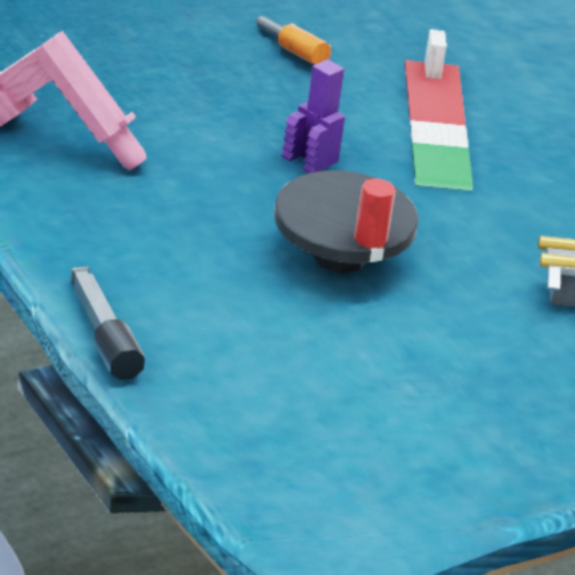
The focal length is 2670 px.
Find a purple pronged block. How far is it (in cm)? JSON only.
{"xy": [322, 151], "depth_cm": 164.5}
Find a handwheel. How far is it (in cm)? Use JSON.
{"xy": [344, 224], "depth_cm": 154.7}
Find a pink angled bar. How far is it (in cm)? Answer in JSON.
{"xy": [87, 92], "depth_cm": 159.7}
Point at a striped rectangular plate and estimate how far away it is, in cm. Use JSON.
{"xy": [426, 108], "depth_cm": 172.9}
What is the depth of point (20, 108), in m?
1.62
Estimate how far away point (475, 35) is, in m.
1.82
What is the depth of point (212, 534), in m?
1.37
